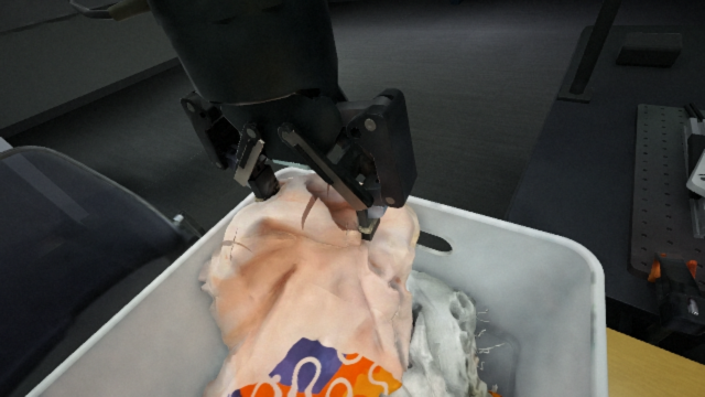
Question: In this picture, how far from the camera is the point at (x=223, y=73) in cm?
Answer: 11.5 centimeters

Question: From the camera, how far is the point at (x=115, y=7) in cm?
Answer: 14.7 centimeters

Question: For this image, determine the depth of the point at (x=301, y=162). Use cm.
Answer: 17.2 centimeters

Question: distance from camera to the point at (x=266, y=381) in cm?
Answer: 19.5 centimeters

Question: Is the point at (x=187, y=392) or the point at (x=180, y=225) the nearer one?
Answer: the point at (x=187, y=392)

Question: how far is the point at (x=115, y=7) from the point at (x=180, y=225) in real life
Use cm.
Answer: 45.8 centimeters

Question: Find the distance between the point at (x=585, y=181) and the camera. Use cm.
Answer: 47.6 centimeters

